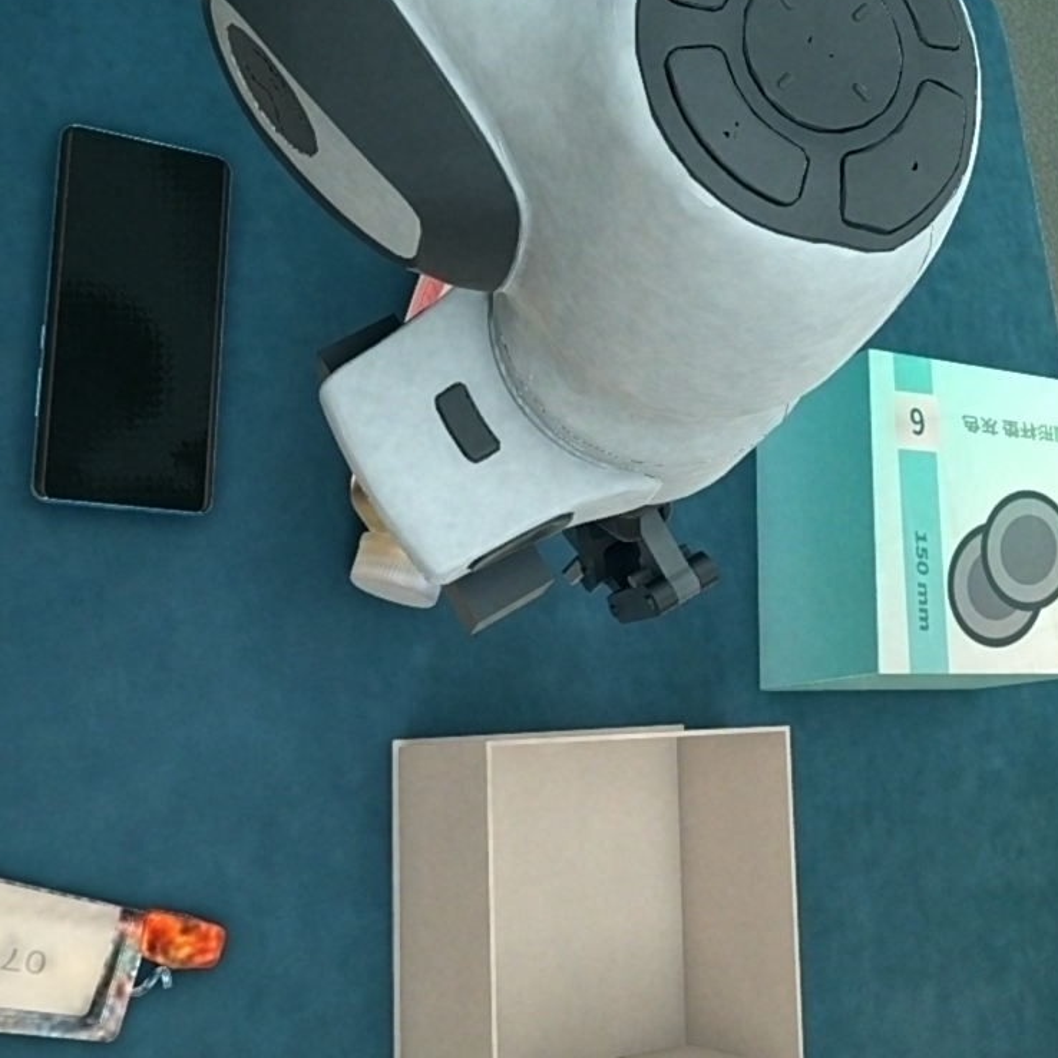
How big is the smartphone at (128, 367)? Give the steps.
True size ≈ 16.4 cm
Endpoints: (120, 510), (142, 139)
Size in the image = √((142 - 120)² + (510 - 139)²) = 372 px
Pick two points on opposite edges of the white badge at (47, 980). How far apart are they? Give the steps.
True size ≈ 5.6 cm
Endpoints: (43, 1036), (56, 892)
Size in the image = √((56 - 43)² + (1036 - 892)²) = 145 px
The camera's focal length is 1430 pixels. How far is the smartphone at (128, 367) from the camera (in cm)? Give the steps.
Depth = focal length × true size / size in the image = 1430 × 16.4 / 372 = 63.0 cm
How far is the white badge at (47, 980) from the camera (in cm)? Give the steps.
Depth = focal length × true size / size in the image = 1430 × 5.6 / 145 = 55.2 cm
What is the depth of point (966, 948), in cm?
83.6
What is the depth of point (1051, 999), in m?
0.867
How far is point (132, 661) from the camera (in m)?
0.606
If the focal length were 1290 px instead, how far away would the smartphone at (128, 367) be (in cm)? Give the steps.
Depth = focal length × true size / size in the image = 1290 × 16.4 / 372 = 56.9 cm
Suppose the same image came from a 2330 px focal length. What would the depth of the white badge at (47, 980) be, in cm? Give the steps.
Depth = focal length × true size / size in the image = 2330 × 5.6 / 145 = 90.0 cm
